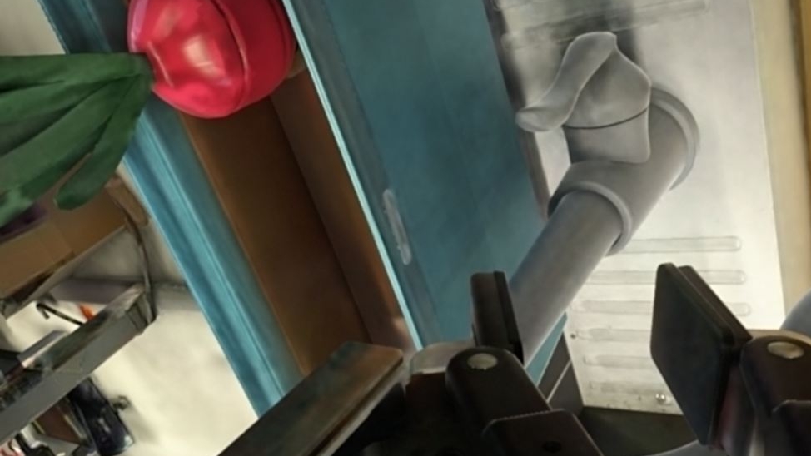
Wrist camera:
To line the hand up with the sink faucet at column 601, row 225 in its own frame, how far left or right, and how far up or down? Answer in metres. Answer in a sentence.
It's 0.033 m right and 0.023 m down.
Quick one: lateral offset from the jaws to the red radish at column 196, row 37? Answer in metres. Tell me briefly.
For the red radish: 0.098 m left.
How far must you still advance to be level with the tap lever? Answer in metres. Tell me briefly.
0.147 m.
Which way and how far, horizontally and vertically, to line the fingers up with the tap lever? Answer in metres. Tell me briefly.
Roughly 0.034 m right and 0.022 m up.
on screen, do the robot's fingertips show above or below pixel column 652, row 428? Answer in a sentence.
The robot's fingertips appear above pixel column 652, row 428 in the 2D image.
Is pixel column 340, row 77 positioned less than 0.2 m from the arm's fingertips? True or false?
True
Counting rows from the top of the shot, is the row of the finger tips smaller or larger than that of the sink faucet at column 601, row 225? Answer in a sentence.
The row number is larger for the finger tips.
